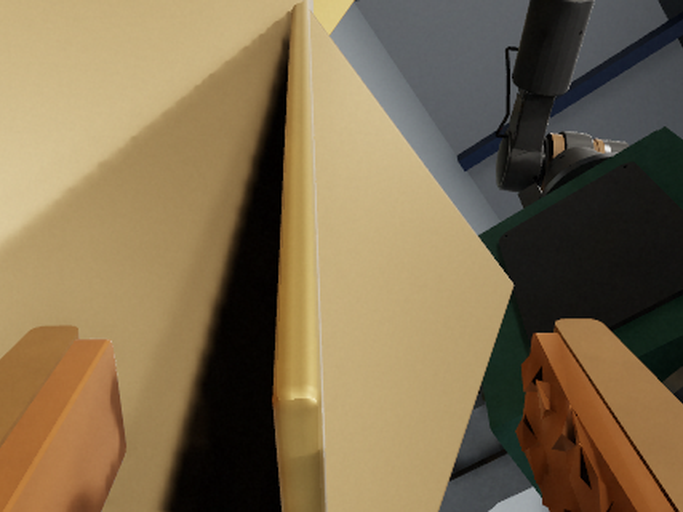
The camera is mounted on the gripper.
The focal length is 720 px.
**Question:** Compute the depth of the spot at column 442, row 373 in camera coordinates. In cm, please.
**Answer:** approx. 17.1 cm

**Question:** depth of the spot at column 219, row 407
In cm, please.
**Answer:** approx. 12.5 cm

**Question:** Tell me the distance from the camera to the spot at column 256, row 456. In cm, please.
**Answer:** approx. 12.9 cm

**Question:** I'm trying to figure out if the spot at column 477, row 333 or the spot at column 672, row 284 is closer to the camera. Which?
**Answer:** the spot at column 477, row 333

